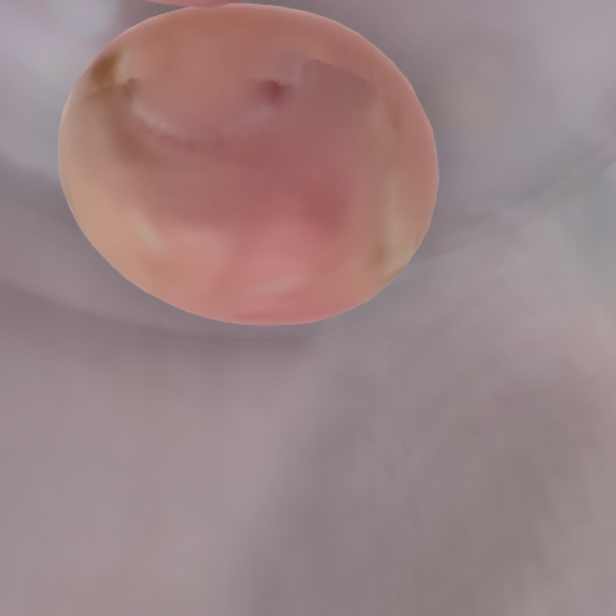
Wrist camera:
Pixel x=240, y=592 lies at roughly 11.6 cm from the camera.
The distance of pixel x=269, y=553 from pixel x=71, y=50 is about 7.9 cm.
Pixel x=71, y=50 has a depth from the camera of 14.1 cm.
